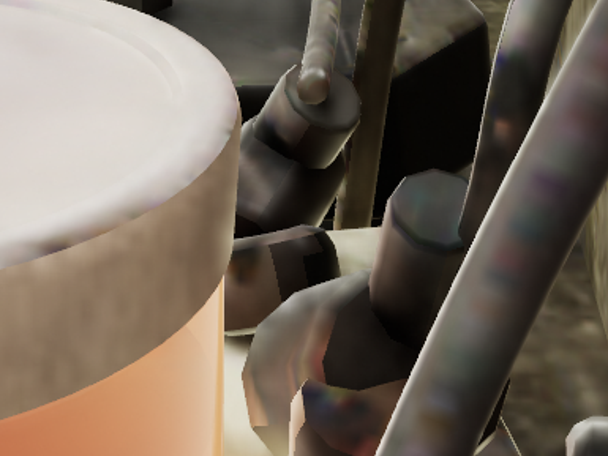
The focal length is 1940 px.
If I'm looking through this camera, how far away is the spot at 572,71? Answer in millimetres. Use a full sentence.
From the viewpoint of this photo, the spot at 572,71 is 149 mm away.
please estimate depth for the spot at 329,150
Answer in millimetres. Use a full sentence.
The camera sees the spot at 329,150 at a depth of 310 mm.
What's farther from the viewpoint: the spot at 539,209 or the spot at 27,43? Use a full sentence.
Comparing the spot at 27,43 and the spot at 539,209, the more distant object is the spot at 27,43.
